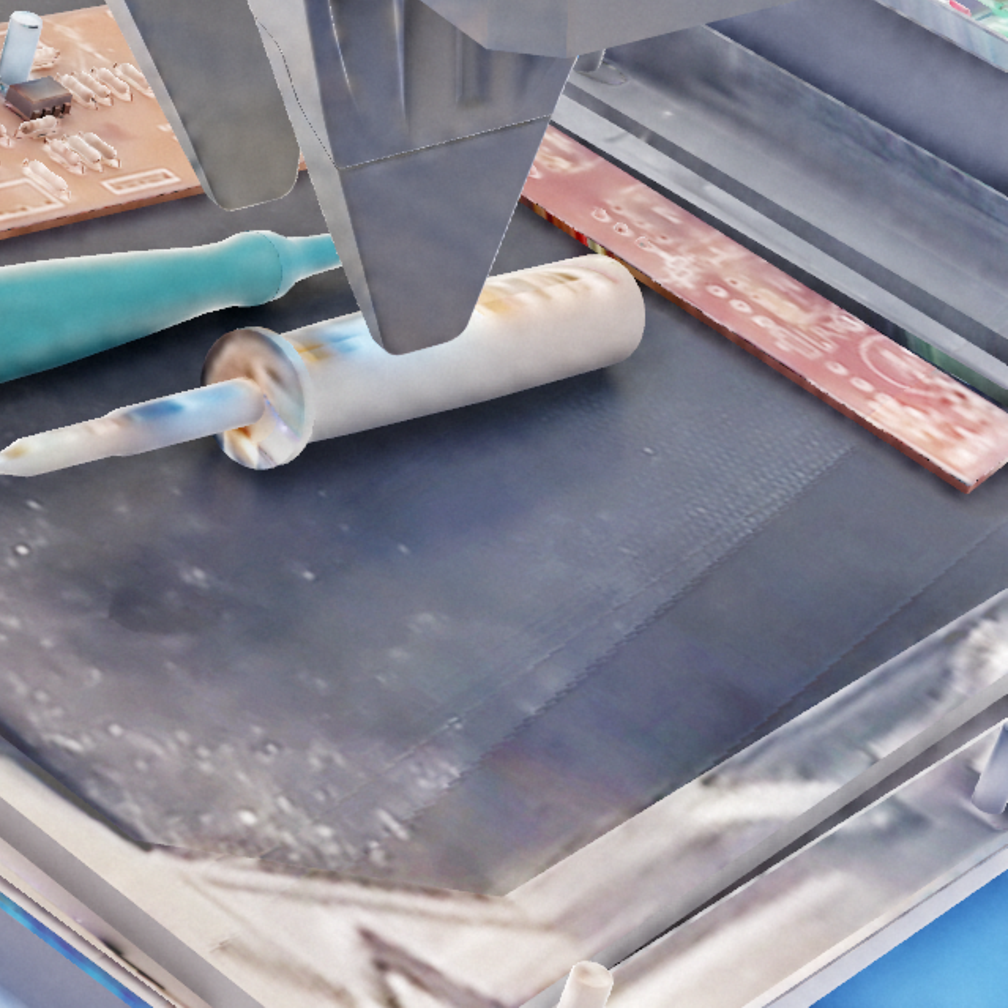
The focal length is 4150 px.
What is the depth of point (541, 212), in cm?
67.4
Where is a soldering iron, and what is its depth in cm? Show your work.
Position in the image: (253, 392)
Edge pixels: (302, 328), (329, 438)
Size in the image = sqrt((329 - 302)^2 + (438 - 328)^2) = 113 px
Real size: about 1.6 cm
Depth = focal length * real size / size in the image = 4150 * 1.6 / 113 = 58.8 cm
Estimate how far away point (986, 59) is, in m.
0.694
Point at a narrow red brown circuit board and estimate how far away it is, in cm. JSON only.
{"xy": [657, 227], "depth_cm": 67.9}
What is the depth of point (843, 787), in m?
0.547
